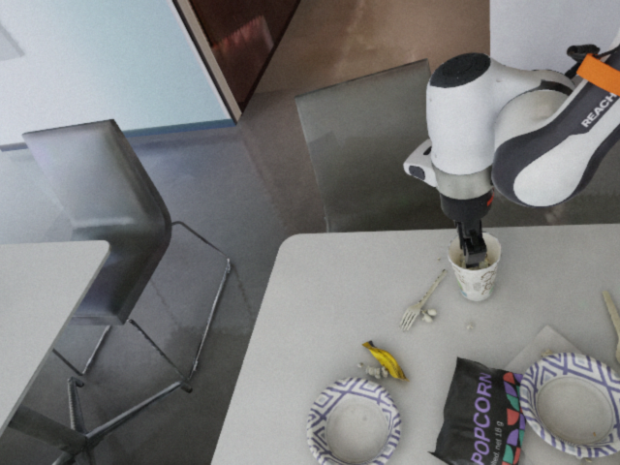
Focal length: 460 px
[INFO] depth order the cream utensil near column 415, row 309 vs the black popcorn snack bag near column 466, row 430 - farther: the cream utensil
[INFO] the paper cup near column 483, row 281 z distance from camera: 77.8 cm
[INFO] the spot at column 183, row 341 or the white blue patterned bowl near column 561, row 382 farther away: the spot at column 183, row 341
[INFO] closer to camera (the yellow wrapper near column 387, row 361 vs the spot at column 225, row 387): the yellow wrapper near column 387, row 361
[INFO] distance from camera to the chair near column 78, row 177: 174.6 cm
[INFO] the spot at column 487, row 255 depth: 81.9 cm
